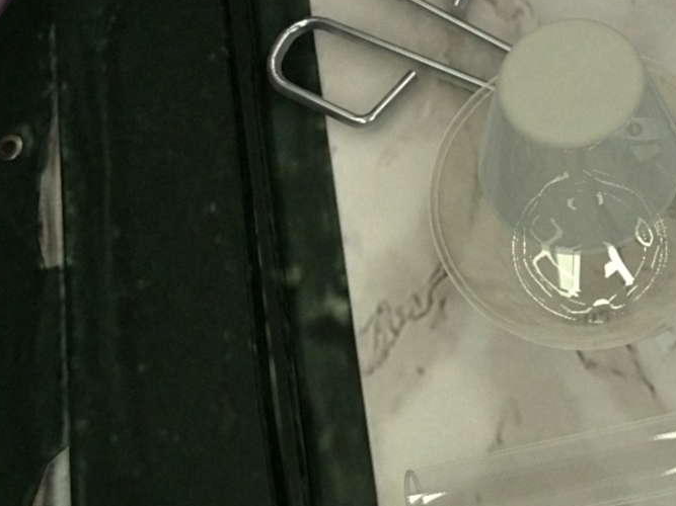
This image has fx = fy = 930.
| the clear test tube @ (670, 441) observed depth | 222 mm |
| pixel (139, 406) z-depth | 286 mm |
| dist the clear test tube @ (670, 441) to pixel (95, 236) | 188 mm |
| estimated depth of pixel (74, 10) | 341 mm |
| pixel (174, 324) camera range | 291 mm |
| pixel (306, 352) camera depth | 291 mm |
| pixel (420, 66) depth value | 290 mm |
